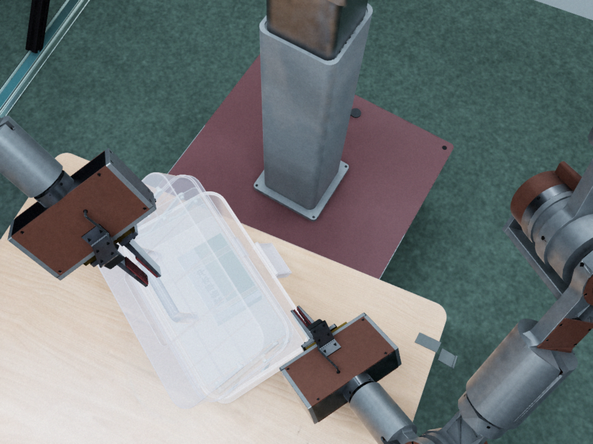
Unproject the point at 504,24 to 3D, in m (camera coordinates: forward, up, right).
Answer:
(2.107, 0.699, 0.736)

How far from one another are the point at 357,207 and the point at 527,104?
34.70 inches

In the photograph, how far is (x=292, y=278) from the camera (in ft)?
3.519

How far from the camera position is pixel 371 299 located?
106.2 cm

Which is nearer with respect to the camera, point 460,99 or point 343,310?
point 343,310

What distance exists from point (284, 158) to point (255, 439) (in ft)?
1.897

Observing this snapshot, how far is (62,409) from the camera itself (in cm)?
97.3

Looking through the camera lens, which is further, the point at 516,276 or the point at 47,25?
the point at 47,25

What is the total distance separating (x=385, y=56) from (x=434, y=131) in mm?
324

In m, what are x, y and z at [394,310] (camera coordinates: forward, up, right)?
(1.056, -0.158, 0.173)

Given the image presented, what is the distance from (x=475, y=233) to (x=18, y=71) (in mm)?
1526

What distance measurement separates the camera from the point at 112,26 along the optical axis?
203.6 cm

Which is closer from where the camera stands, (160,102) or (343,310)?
(343,310)

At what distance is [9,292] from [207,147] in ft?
2.040

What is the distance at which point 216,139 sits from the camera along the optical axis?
151.5 centimetres

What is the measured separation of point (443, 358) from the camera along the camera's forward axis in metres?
1.050

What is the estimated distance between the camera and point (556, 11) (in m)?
2.141

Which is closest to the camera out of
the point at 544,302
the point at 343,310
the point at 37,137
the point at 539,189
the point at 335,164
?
the point at 539,189

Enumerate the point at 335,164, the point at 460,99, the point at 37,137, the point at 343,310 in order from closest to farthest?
the point at 343,310, the point at 335,164, the point at 37,137, the point at 460,99

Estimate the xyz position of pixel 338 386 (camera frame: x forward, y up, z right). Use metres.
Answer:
(0.810, -0.224, 0.057)

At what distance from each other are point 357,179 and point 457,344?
562mm

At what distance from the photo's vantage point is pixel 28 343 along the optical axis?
3.320 feet

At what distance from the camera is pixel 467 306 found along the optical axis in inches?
66.80
